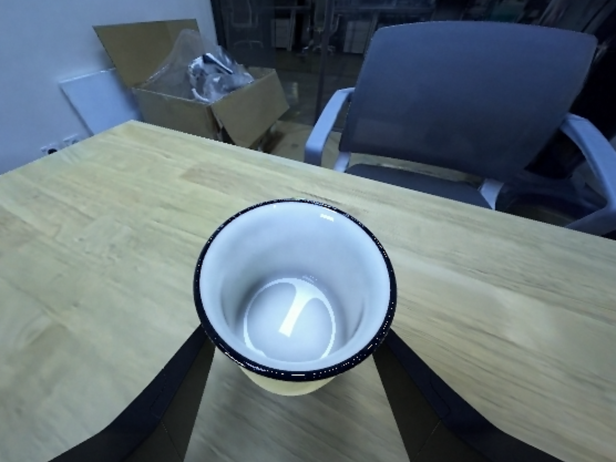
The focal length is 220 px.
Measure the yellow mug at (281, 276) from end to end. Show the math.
True size ≈ 9.3 cm
Endpoints: (226, 221), (364, 359)
Size in pixels = sqrt((364 - 226)^2 + (359 - 221)^2) = 195 px
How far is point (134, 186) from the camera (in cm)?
32.1
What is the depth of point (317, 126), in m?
0.56
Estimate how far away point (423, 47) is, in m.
0.57
